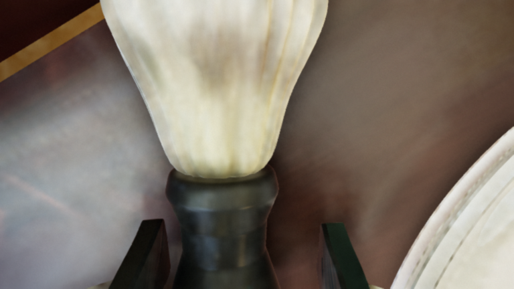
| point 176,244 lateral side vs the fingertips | Left |
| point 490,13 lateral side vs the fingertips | Right |
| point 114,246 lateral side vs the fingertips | Left |
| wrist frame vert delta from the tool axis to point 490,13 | 7 cm up |
